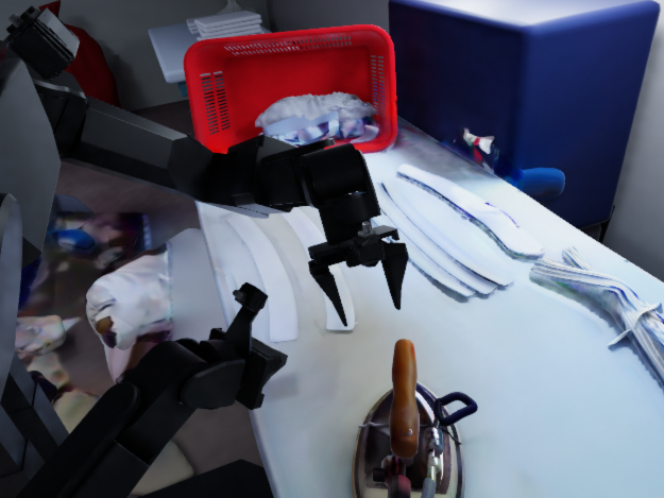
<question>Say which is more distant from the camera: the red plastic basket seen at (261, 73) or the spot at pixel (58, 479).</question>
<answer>The red plastic basket seen at (261, 73), by depth.</answer>
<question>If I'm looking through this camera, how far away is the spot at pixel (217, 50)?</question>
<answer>Estimated at 147 cm.</answer>
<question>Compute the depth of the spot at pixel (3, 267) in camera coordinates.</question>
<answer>The camera is 29 cm from the spot at pixel (3, 267).</answer>
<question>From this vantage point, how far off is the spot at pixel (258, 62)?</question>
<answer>Approximately 160 cm.</answer>
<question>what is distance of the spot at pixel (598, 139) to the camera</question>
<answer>The camera is 127 cm from the spot at pixel (598, 139).</answer>
